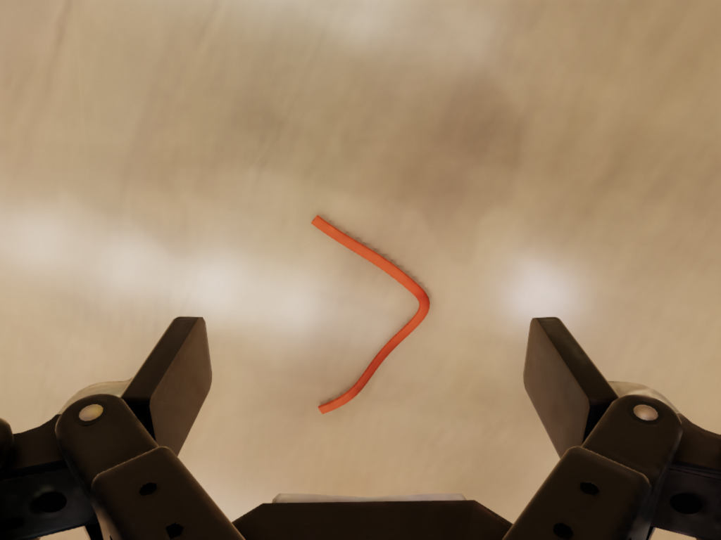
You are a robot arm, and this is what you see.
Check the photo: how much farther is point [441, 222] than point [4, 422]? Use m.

0.076

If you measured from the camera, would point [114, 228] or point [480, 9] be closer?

point [480, 9]

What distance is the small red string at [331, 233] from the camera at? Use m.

0.170

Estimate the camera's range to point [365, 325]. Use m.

0.185

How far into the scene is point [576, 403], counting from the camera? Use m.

0.111

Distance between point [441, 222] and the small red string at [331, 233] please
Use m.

0.035

